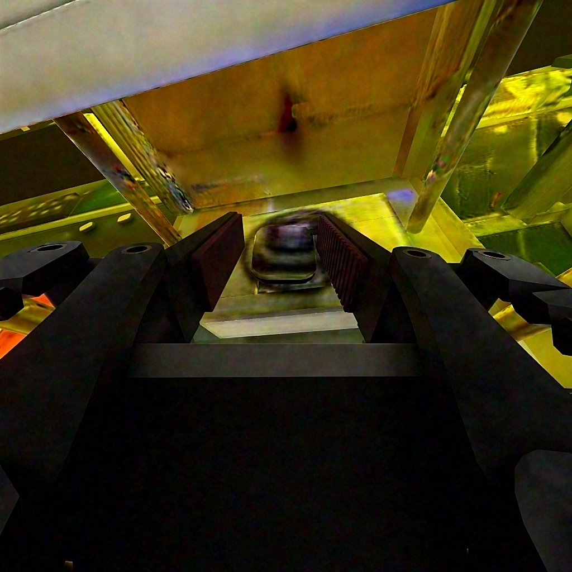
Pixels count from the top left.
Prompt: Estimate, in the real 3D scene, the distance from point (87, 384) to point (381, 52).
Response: approx 26.5 centimetres

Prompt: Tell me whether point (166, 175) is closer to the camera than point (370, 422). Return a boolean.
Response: False

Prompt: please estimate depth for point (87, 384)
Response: Close to 1.6 centimetres.

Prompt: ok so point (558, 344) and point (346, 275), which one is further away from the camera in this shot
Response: Point (346, 275) is further away.

